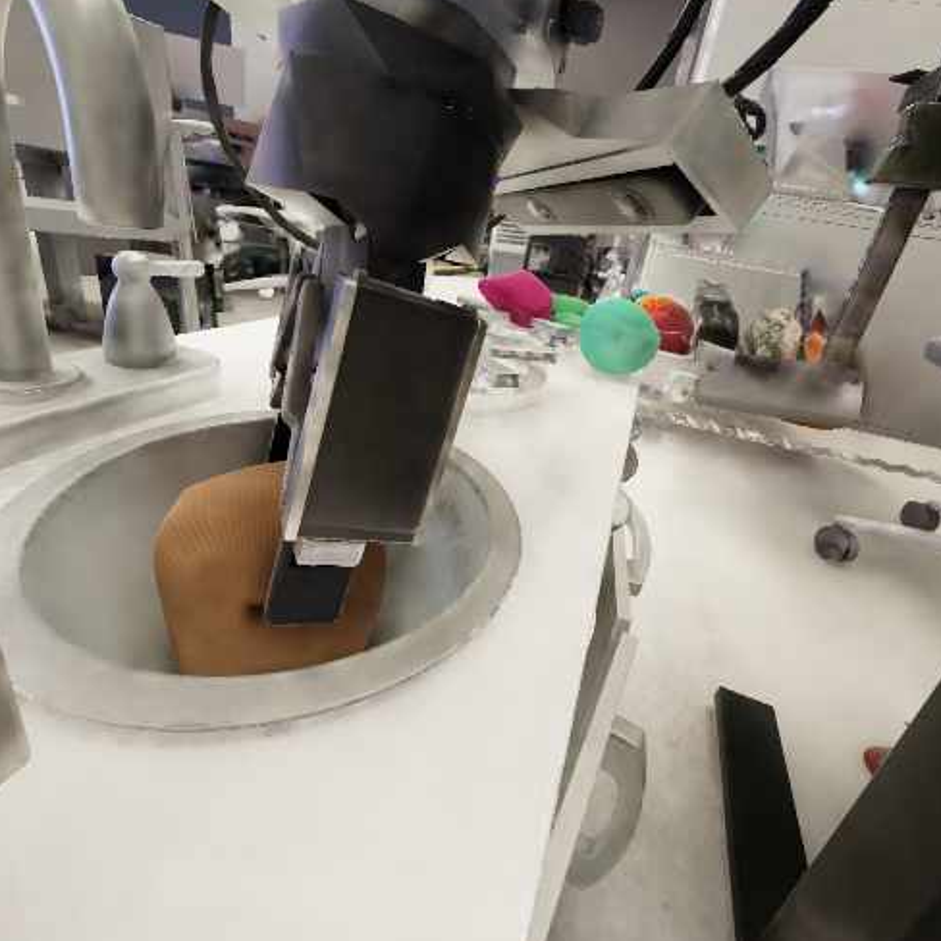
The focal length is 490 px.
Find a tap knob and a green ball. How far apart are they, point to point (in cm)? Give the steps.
Tap knob: pixel (126, 311), depth ≈ 22.0 cm
Green ball: pixel (608, 326), depth ≈ 37.4 cm
Difference in the image plane ≈ 25.6 cm
Depth difference = 37.4 − 22.0 = 15.4 cm
Total distance = √(difference in the image plane² + depth difference²) = √(25.6² + 15.4²) = 29.9 cm
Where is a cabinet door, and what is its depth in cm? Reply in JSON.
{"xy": [565, 857], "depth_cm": 17.0}
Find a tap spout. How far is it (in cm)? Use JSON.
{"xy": [110, 168], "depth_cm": 12.2}
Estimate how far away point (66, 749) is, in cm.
9.4
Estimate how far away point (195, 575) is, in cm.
14.4
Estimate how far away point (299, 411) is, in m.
0.132
